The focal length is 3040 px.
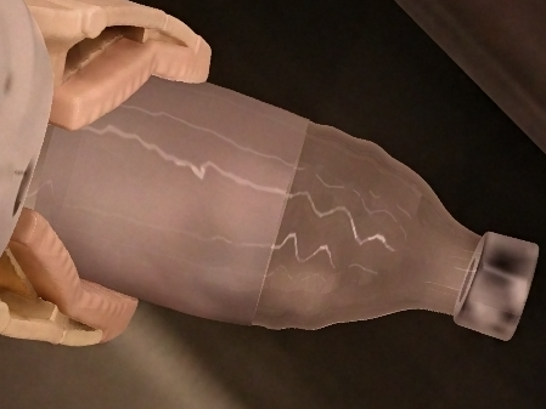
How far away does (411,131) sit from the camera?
1.18 m

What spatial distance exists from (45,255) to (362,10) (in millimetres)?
397

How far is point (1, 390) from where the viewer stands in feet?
3.79

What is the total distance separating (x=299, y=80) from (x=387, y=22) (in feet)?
0.14

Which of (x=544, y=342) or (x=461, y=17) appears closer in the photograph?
(x=461, y=17)

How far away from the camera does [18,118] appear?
29.94 inches

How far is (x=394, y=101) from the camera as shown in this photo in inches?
46.62

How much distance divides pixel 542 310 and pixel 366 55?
12.1 cm

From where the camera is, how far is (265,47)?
1.19 m

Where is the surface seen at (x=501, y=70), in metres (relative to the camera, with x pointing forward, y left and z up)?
(0.929, -0.070, 0.041)

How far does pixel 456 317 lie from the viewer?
2.891 feet

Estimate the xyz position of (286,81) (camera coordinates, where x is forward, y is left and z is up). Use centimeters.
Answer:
(118.5, -0.5, 4.8)

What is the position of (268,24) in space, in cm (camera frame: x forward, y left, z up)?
(119.0, 0.2, 7.0)

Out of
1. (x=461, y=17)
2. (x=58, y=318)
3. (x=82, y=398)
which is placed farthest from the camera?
(x=82, y=398)

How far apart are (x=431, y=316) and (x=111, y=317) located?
316 millimetres

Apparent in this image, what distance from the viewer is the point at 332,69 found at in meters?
1.19

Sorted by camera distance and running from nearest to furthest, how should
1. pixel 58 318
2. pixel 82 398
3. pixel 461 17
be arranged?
pixel 58 318 < pixel 461 17 < pixel 82 398

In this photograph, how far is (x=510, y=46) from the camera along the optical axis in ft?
2.96

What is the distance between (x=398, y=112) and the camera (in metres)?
1.18

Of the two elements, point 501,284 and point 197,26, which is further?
point 197,26

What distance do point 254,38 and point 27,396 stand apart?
166 millimetres

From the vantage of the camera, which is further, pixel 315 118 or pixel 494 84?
pixel 315 118

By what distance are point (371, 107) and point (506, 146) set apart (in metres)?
0.05
